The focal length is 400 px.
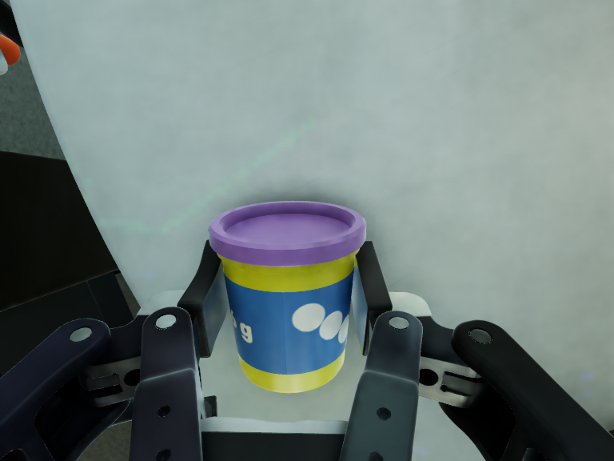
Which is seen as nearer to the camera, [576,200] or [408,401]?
[408,401]

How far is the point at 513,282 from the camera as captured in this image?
0.517 feet

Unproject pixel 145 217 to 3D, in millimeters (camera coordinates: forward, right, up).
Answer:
(170, -70, 6)

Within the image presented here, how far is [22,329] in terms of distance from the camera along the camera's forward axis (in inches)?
29.69

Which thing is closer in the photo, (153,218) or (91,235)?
(153,218)

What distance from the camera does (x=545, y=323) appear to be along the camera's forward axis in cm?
15.8

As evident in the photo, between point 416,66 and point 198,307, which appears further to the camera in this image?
point 416,66

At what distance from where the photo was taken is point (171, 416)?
7.4cm

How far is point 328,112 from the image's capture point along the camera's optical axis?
6.18 inches

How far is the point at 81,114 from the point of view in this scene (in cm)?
16.7

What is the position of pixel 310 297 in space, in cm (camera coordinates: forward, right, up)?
(11.6, 0.1, -2.0)

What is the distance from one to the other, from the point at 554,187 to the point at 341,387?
117mm

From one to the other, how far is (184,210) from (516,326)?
0.144 meters

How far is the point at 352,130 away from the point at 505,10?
0.229 ft

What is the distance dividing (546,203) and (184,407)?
0.146 meters

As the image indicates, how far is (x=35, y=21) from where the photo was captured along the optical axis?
16.4 centimetres

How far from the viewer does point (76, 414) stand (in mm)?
102
